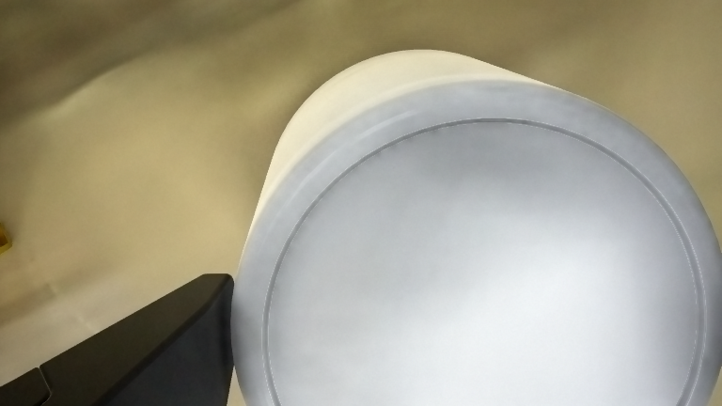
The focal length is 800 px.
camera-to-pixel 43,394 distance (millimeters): 73
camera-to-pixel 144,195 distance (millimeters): 183
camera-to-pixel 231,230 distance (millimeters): 185
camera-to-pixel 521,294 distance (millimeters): 104
